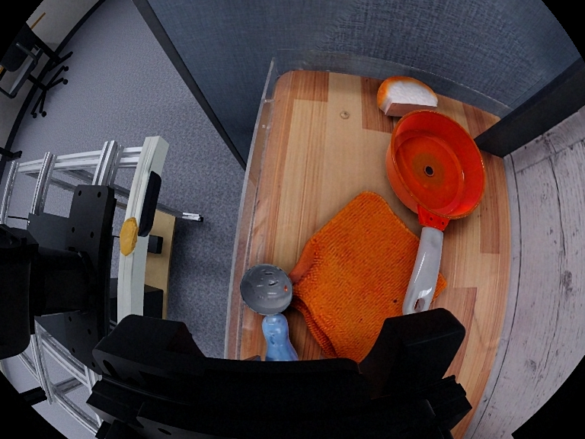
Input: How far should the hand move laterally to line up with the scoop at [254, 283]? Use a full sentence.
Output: For the fingers to line up with the scoop, the hand should shift 2.5 cm left.
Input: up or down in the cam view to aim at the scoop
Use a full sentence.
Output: Aiming the end effector at the scoop requires, in the camera image, a move up.
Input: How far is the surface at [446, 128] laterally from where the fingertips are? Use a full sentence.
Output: The left/right gap between the gripper fingers and the surface at [446, 128] measures 13.8 cm right.
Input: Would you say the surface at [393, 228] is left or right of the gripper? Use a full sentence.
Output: To center on the surface at [393, 228], the arm must translate right.
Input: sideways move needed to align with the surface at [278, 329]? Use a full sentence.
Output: The lateral shift required before the jaws line up with the surface at [278, 329] is 0.7 cm left.
